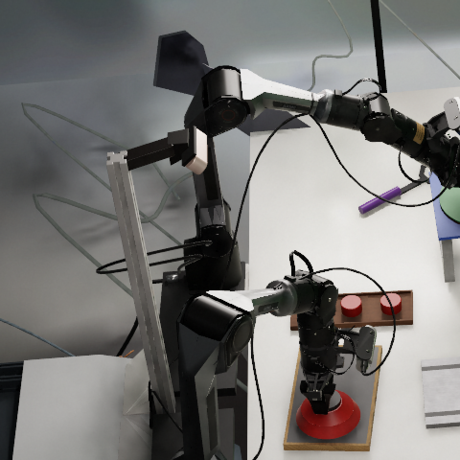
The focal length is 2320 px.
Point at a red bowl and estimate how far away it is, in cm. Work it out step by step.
Pixel: (338, 424)
Edge pixels: (297, 424), (359, 407)
Span in the image = sqrt((359 - 297)^2 + (424 - 407)^2) = 64 px
True span: about 10.4 cm
Depth = focal length * true span / span in the image = 2320 * 10.4 / 64 = 377.0 cm
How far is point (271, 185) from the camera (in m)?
4.25
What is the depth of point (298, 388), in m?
3.84
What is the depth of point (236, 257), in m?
4.01
